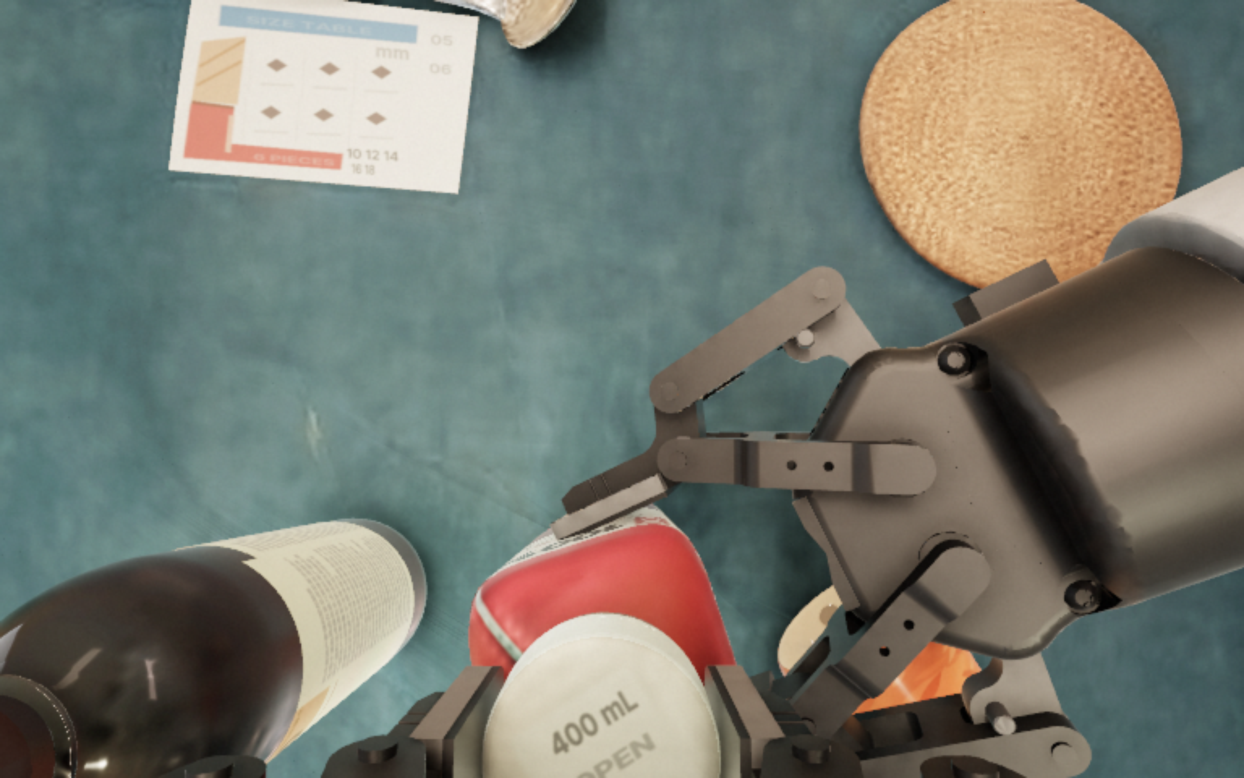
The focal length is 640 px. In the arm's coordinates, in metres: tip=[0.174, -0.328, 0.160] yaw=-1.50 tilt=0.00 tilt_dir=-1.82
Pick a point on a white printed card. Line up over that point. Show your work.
White printed card: pixel (313, 117)
Where the gripper would land: (612, 575)
Gap right in the image ≈ -0.148 m
Gap up in the image ≈ 0.220 m
Image right, in the arm's axes = (cos(yaw), sin(yaw)) = (cos(-1.50), sin(-1.50)) = (0.071, -0.997)
Image up, in the arm's axes = (-sin(yaw), cos(yaw)) = (0.997, 0.071)
Move = gap right × image right + gap up × image up = -0.148 × (0.071, -0.997) + 0.220 × (0.997, 0.071) = (0.209, 0.163) m
New position = tip + move = (0.174, -0.328) + (0.209, 0.163) = (0.383, -0.165) m
Length of the move = √(0.209² + 0.163²) = 0.265 m
Lined up already (within 0.02 m)? 0.265 ≥ 0.02, so no
